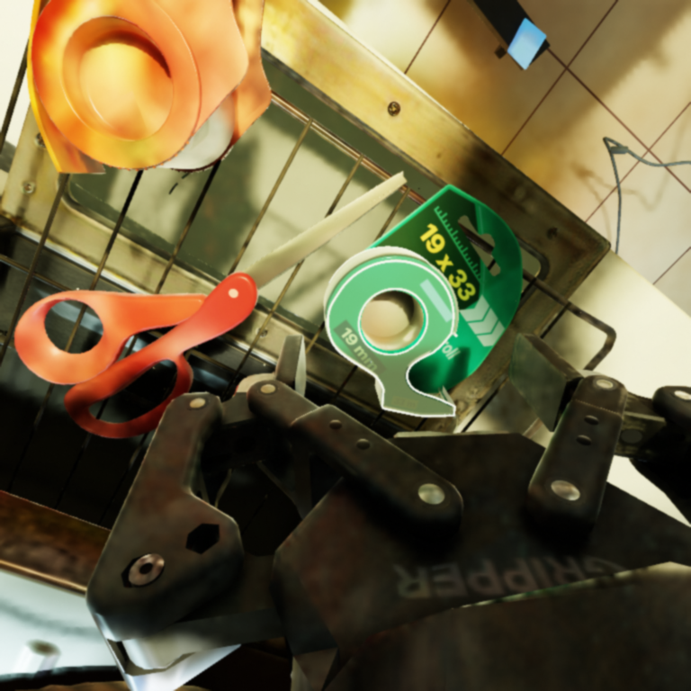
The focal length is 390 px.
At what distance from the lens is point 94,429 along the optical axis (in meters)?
0.209

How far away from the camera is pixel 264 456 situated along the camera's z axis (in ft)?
0.376

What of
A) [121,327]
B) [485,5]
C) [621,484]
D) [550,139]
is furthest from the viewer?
[550,139]

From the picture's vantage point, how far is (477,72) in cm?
105.9

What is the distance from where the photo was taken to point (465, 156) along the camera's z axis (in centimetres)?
24.0

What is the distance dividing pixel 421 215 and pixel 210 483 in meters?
0.144

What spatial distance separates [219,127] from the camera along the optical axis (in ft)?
0.481

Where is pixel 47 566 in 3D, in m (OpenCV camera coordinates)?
(-0.085, 0.063, 0.112)

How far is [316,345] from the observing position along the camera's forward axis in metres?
0.283

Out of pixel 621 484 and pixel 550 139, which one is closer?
pixel 621 484

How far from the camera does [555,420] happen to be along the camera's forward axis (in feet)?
0.425

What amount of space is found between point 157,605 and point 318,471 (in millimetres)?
43

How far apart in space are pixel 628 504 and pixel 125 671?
0.098 m

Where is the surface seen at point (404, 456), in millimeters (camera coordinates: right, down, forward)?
(12, 23, 81)

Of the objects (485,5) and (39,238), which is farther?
(485,5)

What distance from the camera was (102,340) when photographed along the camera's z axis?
0.638 ft

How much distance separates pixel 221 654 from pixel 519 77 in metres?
1.364
